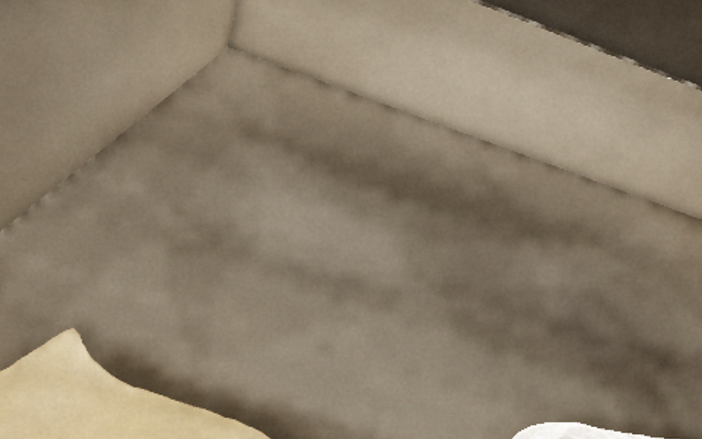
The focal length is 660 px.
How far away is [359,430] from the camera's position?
0.26m

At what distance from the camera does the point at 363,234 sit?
0.39 m

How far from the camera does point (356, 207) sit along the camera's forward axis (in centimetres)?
41.1

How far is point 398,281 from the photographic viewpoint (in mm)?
357

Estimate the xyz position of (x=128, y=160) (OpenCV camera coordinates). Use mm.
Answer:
(-120, -32, 383)

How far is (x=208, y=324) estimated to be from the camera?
0.29 metres

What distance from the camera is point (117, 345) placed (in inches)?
10.54

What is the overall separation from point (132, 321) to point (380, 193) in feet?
0.65

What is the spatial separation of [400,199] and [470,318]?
115 mm

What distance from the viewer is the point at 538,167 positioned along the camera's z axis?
21.97 inches

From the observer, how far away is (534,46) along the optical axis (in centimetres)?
52.9

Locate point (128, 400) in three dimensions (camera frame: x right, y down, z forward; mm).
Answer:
(-67, 56, 209)

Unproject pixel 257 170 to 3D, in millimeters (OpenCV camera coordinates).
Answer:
(-54, -29, 414)

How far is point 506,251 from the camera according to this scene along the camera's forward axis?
0.42 metres
